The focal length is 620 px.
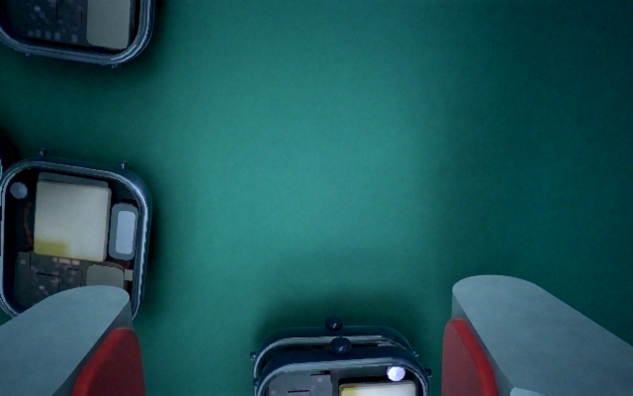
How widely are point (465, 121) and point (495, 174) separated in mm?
17

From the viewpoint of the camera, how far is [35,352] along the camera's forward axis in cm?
11.0

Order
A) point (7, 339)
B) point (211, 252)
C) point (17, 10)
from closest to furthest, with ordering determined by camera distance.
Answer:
1. point (7, 339)
2. point (17, 10)
3. point (211, 252)

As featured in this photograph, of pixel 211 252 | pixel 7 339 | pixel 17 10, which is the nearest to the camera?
pixel 7 339

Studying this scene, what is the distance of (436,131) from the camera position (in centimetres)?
15.9

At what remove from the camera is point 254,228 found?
0.166m

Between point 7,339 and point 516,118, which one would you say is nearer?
point 7,339

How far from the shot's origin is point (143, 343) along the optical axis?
0.175 metres

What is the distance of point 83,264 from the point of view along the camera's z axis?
158 mm

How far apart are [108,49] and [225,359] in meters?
0.090

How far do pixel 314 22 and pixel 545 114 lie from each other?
0.064 meters

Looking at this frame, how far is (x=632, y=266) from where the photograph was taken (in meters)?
0.172

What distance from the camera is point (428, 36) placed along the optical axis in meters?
0.153

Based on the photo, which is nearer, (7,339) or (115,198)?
(7,339)

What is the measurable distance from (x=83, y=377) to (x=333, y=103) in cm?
8.7

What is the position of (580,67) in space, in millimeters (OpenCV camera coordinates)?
(67, -33, 156)

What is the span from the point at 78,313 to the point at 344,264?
7.2 cm

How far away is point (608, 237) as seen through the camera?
169 mm

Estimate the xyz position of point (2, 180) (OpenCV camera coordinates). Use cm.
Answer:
(-7.6, -0.4, 14.9)

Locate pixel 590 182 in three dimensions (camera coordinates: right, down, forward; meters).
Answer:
(0.073, -0.004, 0.165)

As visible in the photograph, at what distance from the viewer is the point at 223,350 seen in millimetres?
176

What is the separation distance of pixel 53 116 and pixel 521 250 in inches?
5.07
